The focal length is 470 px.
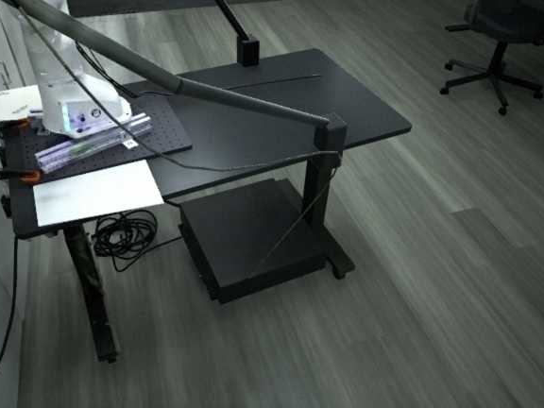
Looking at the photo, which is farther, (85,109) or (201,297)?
(201,297)

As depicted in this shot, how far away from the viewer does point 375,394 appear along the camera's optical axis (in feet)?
5.066

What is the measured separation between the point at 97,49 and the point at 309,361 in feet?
4.240

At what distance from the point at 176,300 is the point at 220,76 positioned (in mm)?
843

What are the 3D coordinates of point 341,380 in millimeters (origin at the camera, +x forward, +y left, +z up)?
(1574, -231, -586)

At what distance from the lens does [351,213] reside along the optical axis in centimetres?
217.2

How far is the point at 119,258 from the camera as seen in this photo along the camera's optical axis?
6.239 ft

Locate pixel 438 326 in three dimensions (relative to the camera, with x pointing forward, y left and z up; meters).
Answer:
(1.747, -0.612, -0.449)

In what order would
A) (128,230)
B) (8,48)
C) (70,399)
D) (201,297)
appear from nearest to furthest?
(70,399) < (201,297) < (128,230) < (8,48)

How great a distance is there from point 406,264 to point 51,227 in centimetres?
140.7

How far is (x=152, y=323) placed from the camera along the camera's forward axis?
1.700 meters

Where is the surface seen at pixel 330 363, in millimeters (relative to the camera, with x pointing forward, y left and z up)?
(1618, -198, -544)

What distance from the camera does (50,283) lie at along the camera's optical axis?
1808mm

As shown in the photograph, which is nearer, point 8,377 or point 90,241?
point 8,377

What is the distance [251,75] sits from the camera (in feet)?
5.248

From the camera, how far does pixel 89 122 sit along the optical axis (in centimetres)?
118.7

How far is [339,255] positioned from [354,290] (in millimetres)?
152

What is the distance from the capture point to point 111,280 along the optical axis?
1832 millimetres

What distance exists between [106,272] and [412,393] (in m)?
1.211

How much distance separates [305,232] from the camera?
1.782m

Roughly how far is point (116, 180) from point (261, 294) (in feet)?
2.776

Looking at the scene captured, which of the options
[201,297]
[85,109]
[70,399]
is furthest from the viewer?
[201,297]

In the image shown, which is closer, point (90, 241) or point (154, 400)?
point (154, 400)
